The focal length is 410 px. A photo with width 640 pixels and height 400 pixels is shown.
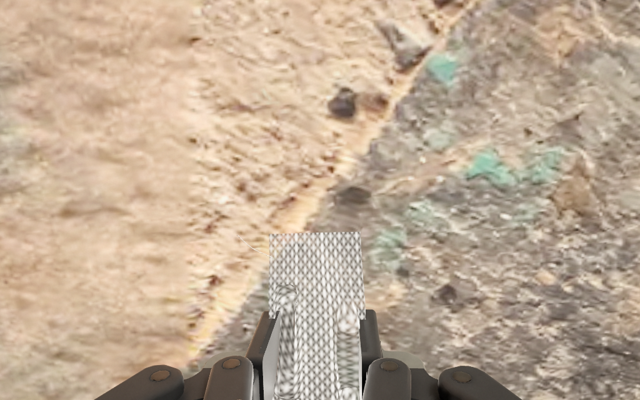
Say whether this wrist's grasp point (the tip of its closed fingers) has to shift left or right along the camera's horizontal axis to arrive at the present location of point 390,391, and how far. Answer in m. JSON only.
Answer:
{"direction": "right", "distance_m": 0.018}

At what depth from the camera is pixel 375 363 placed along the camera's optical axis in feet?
0.379

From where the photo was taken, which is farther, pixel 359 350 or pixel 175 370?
pixel 359 350

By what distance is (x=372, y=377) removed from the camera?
0.357ft

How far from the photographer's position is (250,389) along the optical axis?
10.6 centimetres

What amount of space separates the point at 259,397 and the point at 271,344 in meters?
0.018

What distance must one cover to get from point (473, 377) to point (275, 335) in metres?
0.069

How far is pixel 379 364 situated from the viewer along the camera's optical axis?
0.115 m

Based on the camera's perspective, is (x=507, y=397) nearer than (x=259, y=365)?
Yes

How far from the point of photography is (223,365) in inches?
4.54

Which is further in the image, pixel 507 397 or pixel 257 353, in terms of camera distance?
pixel 257 353

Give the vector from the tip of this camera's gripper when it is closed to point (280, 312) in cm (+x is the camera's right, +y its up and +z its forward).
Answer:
(-1.5, 0.9, -0.3)

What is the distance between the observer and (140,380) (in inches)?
4.30

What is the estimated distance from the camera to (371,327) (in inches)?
5.54

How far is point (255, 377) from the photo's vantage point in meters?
0.120

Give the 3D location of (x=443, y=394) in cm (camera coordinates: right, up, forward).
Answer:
(3.2, -5.0, 10.5)

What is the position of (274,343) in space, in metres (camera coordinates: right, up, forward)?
(-0.016, -0.051, 0.145)

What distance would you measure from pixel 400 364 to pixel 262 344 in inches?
1.77

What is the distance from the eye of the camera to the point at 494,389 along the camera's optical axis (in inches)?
3.98

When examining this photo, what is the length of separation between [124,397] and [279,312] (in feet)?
0.213

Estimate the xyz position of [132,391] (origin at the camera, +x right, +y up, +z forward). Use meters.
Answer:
(-0.048, -0.049, 0.104)

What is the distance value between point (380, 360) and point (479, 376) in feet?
0.086

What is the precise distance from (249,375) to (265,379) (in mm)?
19

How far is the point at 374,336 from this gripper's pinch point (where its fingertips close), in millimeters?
34
